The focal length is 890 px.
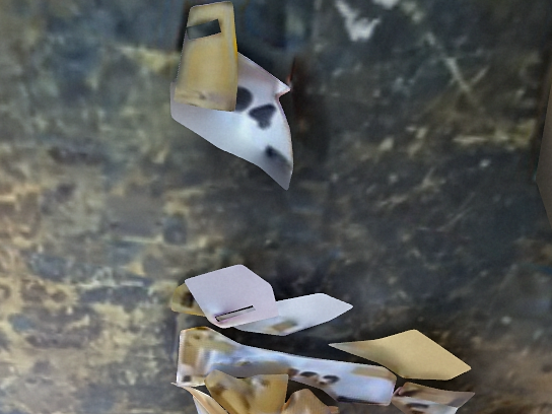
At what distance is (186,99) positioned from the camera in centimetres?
23.6

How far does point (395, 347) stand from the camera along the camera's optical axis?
307 mm

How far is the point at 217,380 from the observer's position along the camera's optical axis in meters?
0.308

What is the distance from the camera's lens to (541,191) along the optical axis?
26.2cm

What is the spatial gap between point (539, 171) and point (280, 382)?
11.0 centimetres

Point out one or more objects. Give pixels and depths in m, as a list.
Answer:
- long curved scrap (194, 361): 0.304 m

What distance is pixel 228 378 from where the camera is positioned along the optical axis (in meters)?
0.306

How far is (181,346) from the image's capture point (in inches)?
11.78

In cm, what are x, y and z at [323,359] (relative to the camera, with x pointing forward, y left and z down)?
(30.2, -1.6, 5.2)

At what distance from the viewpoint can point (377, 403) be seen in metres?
0.324

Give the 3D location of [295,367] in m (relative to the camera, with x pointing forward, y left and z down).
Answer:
(0.308, -0.007, 0.056)

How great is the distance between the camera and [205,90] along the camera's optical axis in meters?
0.229

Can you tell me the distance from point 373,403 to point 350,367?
2.5 cm
